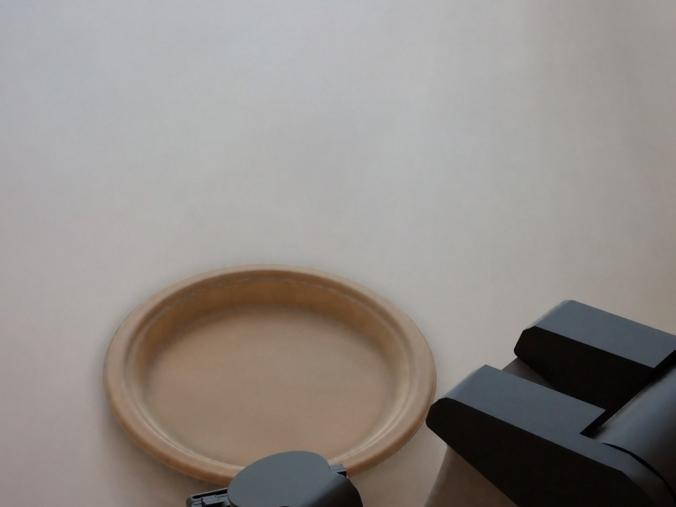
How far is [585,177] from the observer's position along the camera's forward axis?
1.47 metres

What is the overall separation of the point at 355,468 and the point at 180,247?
10.76 inches

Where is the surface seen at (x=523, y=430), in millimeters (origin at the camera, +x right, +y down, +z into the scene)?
(76, 72, 742)

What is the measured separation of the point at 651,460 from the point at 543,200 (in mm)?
740

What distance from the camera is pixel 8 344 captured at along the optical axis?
4.197 feet

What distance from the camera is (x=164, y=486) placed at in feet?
3.91

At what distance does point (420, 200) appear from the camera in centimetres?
143.6

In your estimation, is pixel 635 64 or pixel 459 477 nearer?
pixel 459 477

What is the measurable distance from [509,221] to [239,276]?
0.761 feet

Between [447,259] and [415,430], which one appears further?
[447,259]

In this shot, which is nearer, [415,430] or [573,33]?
[415,430]

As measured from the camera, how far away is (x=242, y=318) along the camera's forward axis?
1.32 meters

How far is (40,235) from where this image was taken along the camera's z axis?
1368mm

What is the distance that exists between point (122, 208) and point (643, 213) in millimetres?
411

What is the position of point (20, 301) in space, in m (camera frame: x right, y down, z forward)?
(-0.229, 0.035, 1.313)

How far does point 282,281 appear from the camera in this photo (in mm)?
1327

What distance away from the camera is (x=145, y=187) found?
4.658ft

